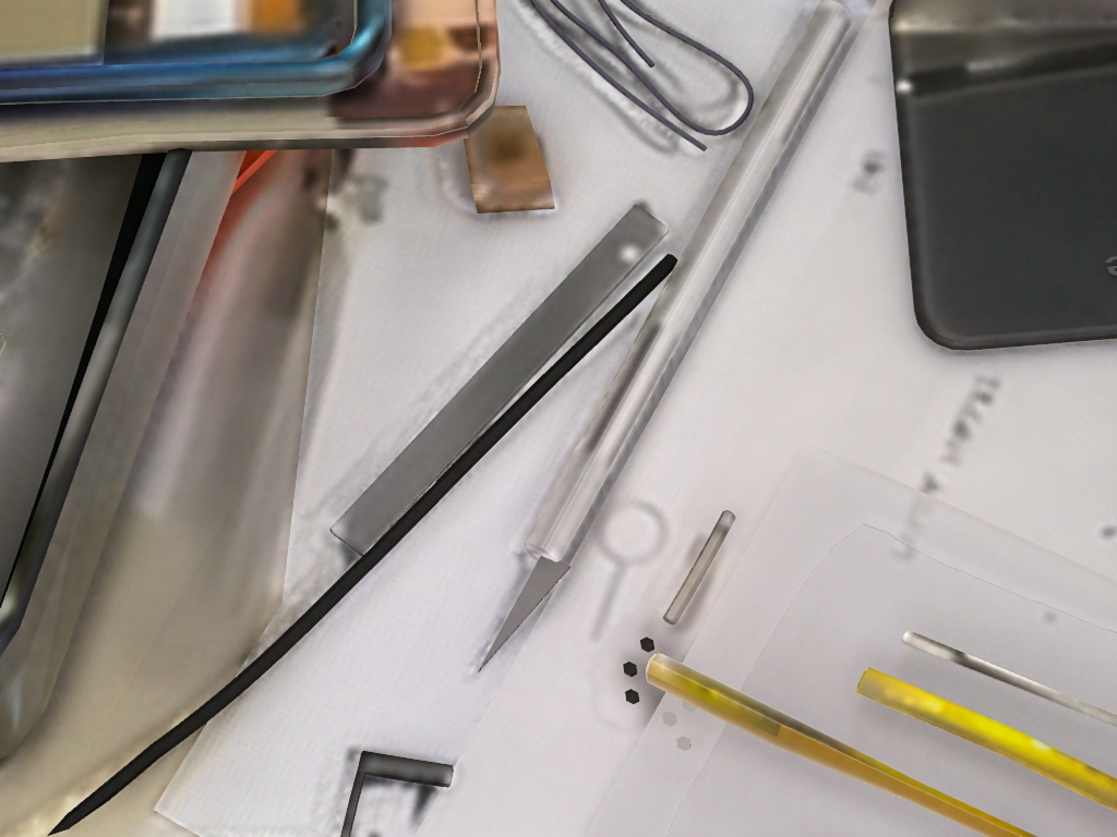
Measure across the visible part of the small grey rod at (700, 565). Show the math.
True size ≈ 2.3 cm
Edges: (668, 623), (731, 512)
Size in the image = √((731 − 668)² + (623 − 512)²) = 128 px
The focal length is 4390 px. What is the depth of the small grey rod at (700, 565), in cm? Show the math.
Distance from the camera = focal length × true size / size in the image = 4390 × 2.3 / 128 = 78.9 cm
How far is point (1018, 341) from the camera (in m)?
0.77
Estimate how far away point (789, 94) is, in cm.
78.7
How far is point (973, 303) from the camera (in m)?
0.77
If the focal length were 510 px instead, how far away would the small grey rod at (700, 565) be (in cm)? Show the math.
Distance from the camera = focal length × true size / size in the image = 510 × 2.3 / 128 = 9.2 cm
